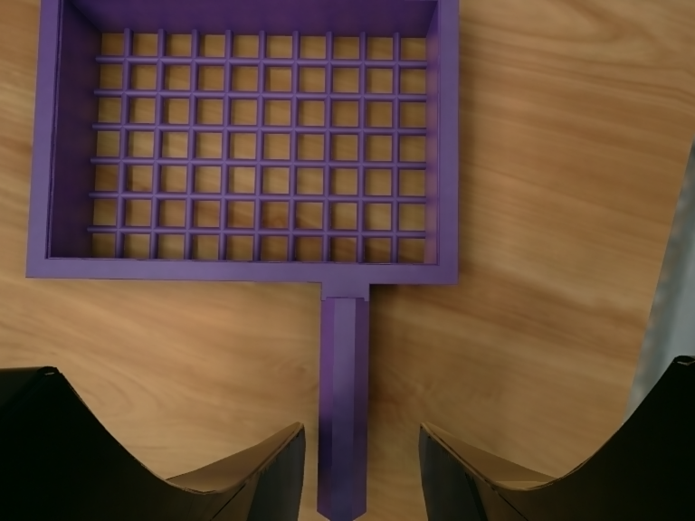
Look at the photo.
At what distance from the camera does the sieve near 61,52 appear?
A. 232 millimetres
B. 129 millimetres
B
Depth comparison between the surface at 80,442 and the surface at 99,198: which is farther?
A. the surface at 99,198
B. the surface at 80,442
A
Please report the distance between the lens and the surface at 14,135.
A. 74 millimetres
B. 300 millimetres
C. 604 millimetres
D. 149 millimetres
D
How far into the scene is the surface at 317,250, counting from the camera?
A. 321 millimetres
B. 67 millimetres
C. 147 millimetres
C
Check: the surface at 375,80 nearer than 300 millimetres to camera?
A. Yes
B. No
A
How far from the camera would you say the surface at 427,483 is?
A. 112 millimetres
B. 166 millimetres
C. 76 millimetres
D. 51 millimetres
A
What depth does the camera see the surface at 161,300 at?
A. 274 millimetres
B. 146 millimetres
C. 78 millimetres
B
